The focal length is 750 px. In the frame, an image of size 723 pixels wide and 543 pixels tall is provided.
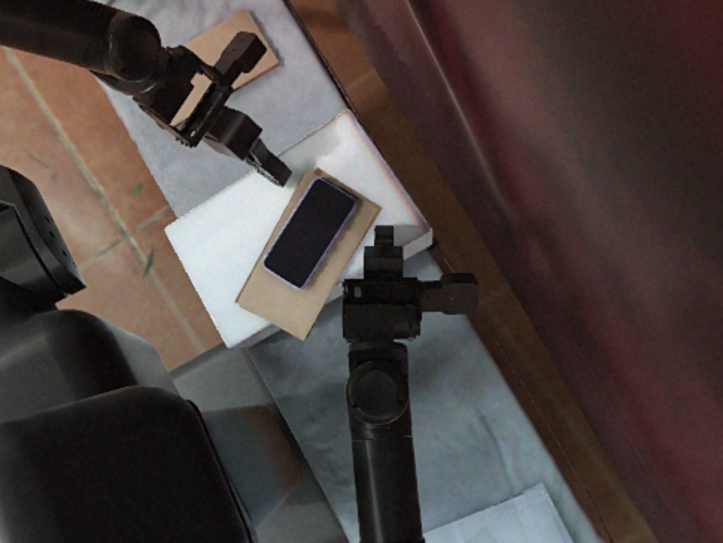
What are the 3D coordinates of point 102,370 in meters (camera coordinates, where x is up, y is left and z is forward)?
(-0.074, 0.193, 0.554)

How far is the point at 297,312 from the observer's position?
3.778ft

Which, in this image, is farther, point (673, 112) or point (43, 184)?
point (43, 184)

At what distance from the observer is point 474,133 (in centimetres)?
139.2

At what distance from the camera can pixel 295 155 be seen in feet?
3.86

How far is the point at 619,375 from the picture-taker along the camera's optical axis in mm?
1327

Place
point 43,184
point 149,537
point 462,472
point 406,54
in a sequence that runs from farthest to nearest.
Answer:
1. point 43,184
2. point 406,54
3. point 462,472
4. point 149,537

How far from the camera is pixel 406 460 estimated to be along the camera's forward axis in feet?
2.86

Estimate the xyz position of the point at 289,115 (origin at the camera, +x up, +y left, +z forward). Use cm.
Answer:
(27.8, 12.8, 135.5)

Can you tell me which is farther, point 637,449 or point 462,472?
point 637,449

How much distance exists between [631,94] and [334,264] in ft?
1.71

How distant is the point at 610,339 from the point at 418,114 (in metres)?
0.68

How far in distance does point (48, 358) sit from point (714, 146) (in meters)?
0.58

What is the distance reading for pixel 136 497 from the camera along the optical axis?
0.41m

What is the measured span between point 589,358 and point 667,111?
2.652 feet

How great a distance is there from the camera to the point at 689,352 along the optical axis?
3.215ft

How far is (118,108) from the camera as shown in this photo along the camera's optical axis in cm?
136.9
